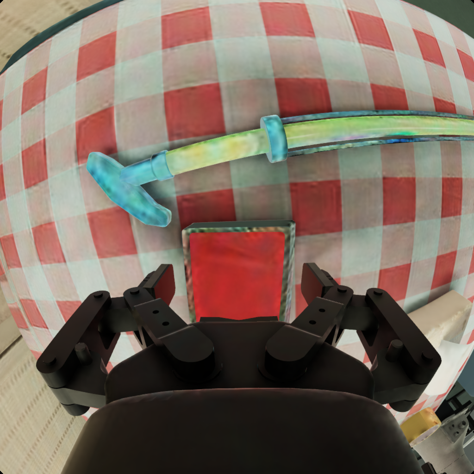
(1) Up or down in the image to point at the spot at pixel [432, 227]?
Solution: up
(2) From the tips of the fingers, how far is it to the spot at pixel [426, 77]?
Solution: around 25.5 cm
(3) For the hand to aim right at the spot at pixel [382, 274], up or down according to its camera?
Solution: down
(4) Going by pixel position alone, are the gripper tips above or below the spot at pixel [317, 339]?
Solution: above
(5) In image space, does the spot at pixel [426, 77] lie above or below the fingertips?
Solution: above
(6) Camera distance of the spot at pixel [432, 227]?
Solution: around 16.7 cm
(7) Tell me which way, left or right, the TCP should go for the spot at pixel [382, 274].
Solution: right
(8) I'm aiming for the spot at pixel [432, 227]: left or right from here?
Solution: right
